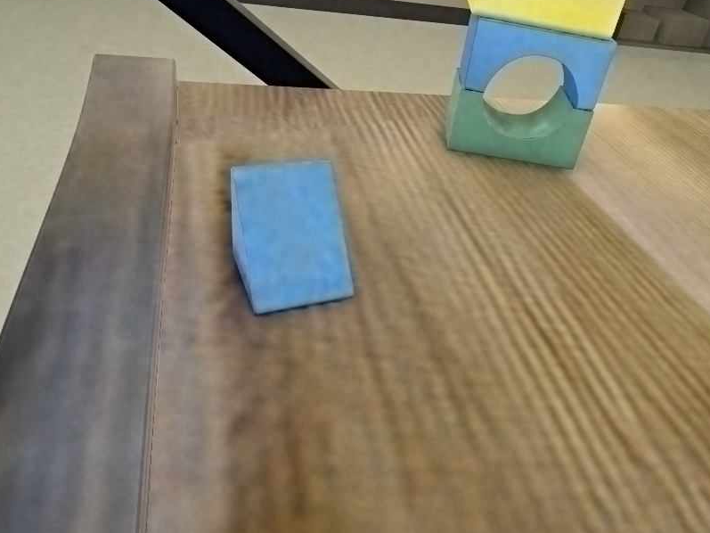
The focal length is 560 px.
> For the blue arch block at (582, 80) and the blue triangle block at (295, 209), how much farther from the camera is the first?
6.4 cm
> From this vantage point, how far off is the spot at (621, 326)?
16.9 cm
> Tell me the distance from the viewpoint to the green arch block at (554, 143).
24.7 cm
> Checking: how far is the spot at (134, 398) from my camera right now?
12.4 cm
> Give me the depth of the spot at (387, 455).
12.8 cm
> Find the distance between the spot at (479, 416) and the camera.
13.8 cm
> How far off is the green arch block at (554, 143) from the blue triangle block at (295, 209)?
14.3 cm
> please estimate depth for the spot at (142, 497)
11.2 cm
